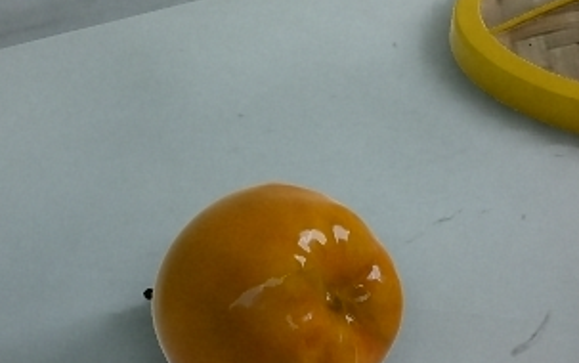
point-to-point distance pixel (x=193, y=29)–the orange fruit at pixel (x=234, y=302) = 0.315m
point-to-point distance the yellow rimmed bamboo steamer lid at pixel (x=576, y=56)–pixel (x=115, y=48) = 0.275m
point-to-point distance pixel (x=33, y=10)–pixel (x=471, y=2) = 0.289m
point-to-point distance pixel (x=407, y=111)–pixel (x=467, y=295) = 0.130m
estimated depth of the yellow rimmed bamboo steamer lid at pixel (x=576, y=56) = 0.366m
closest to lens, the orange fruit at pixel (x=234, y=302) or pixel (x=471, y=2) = the orange fruit at pixel (x=234, y=302)
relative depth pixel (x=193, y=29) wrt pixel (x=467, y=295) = 0.191m
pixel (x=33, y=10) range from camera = 0.468m
